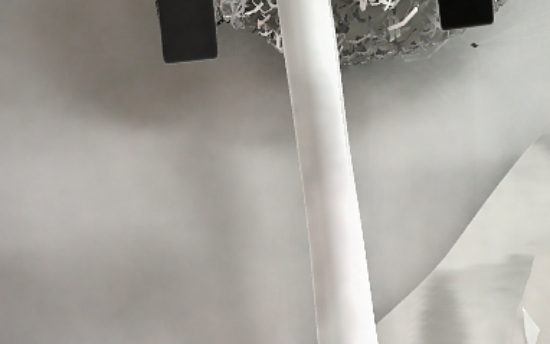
**Question:** Could you estimate how far the point at (x=360, y=266) is from the camera? [centimeters] No need to be exact. Leave out the unit.
**Answer:** 34

**Question:** How far is the point at (x=170, y=177) from me, looking through this camera? [centimeters] No need to be exact. Leave out the unit.
**Answer:** 38

**Question:** If you measured straight from the point at (x=71, y=186) to the point at (x=360, y=266) with a ruler, what would you get? [centimeters] No need to be exact. Leave out the unit.
**Answer:** 6

**Question:** Roughly how far is the point at (x=51, y=147) from the point at (x=185, y=252) in the actual scene? [centimeters] No need to be exact. Leave out the unit.
**Answer:** 3

**Question:** How long would a straight line from the point at (x=133, y=29) to the point at (x=170, y=177) be? [centimeters] No need to be exact. Leave out the unit.
**Answer:** 4

